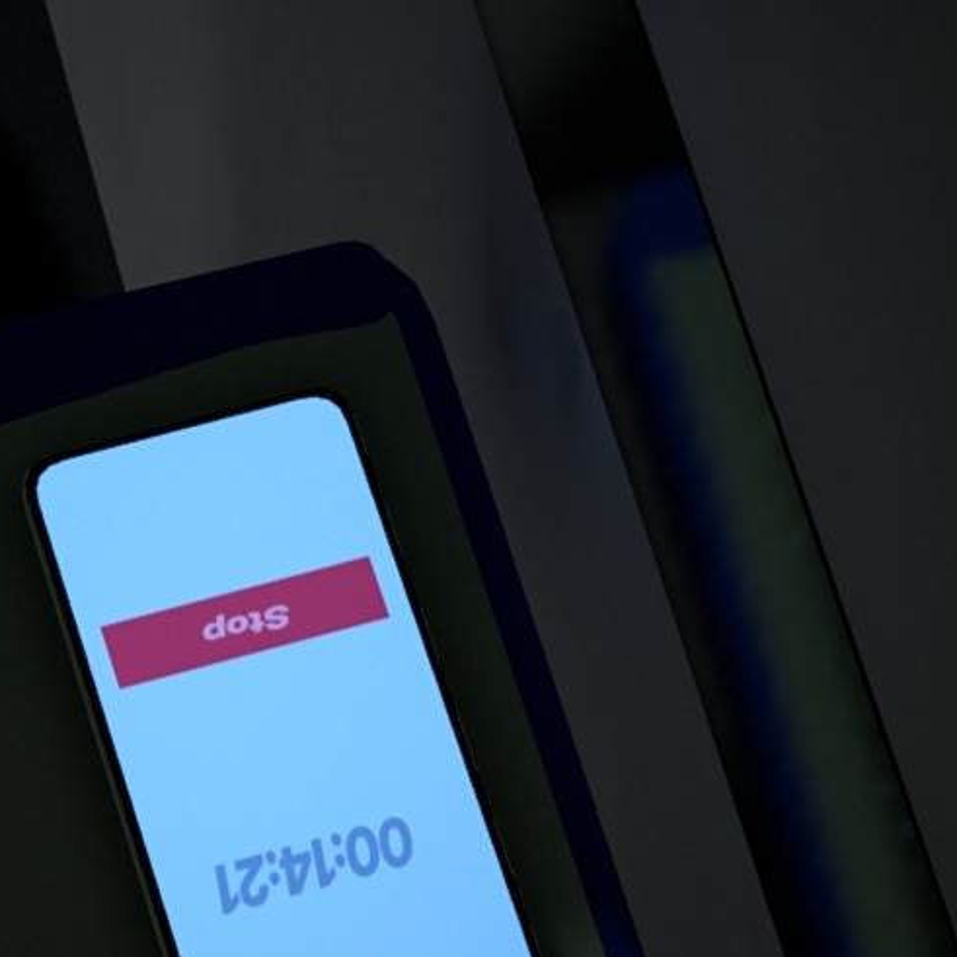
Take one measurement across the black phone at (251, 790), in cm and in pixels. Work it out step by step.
Physical size ~ 7.3 cm
Endpoints: (125, 830), (461, 725)
Apparent size = sqrt((461 - 125)**2 + (830 - 725)**2) = 352 px
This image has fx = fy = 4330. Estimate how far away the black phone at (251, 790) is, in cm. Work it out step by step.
Depth = focal length * physical size / apparent size = 4330 * 7.3 / 352 = 89.8 cm
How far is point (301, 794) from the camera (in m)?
0.889
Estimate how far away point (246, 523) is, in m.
0.913
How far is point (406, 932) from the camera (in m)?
0.878
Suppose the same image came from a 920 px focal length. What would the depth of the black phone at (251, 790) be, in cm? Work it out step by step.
Depth = focal length * physical size / apparent size = 920 * 7.3 / 352 = 19.1 cm
